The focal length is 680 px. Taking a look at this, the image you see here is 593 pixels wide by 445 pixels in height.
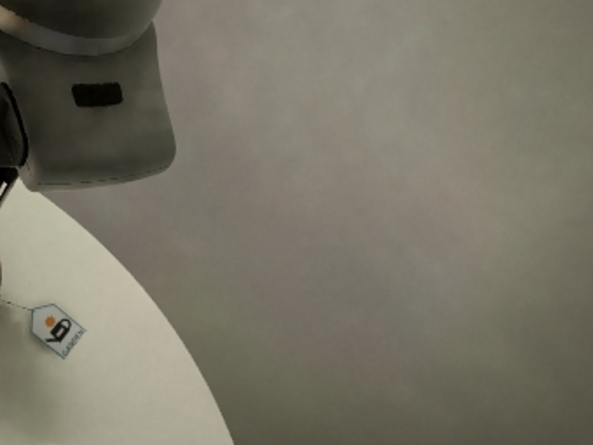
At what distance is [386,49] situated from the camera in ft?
2.115

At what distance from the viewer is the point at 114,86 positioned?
276 millimetres

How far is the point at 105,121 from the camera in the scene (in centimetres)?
27.2

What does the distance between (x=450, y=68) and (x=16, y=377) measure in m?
0.459

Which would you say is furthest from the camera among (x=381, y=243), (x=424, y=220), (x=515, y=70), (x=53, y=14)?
(x=381, y=243)

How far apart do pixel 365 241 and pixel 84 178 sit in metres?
0.513

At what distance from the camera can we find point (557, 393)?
66.7 cm

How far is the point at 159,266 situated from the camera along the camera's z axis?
1.047 meters

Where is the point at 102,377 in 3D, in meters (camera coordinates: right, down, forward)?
(-0.173, 0.138, 0.600)

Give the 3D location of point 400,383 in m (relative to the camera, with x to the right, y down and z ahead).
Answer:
(0.122, 0.189, 0.802)

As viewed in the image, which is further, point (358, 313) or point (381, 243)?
point (358, 313)

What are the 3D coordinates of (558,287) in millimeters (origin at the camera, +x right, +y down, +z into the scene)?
(238, 59, 622)

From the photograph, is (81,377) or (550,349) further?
(550,349)

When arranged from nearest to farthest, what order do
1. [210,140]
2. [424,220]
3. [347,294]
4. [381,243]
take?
1. [424,220]
2. [381,243]
3. [347,294]
4. [210,140]

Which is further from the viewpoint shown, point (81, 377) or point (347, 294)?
point (347, 294)

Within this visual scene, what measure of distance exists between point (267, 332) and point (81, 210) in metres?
0.422

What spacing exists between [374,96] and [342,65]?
0.046 metres

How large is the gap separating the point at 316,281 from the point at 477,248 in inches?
9.02

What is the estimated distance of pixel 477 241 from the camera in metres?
0.660

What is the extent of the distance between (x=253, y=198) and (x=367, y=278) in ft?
0.586

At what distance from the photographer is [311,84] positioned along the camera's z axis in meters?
0.719

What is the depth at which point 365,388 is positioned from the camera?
0.845 m

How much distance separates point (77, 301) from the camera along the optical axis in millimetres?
619
